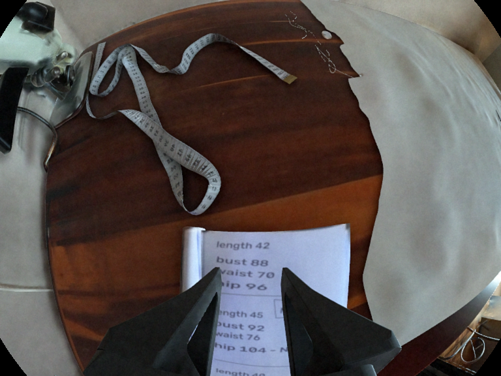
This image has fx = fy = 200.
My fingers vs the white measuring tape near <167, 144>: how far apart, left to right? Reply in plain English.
8.8cm left or so.
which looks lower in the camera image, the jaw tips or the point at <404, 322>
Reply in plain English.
In the camera image, the point at <404, 322> appears lower than the jaw tips.
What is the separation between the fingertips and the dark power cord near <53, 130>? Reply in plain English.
Approximately 36.4cm.
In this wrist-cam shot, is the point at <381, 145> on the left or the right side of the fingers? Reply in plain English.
Right, that's it.
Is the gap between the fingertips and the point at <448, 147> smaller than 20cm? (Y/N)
N
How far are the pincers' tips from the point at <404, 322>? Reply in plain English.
roughly 21.8cm
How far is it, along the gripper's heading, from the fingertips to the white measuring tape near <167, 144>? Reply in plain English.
10.9cm more.
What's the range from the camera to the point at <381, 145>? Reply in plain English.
20.8cm or so.
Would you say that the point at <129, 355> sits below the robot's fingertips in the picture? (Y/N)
Y.
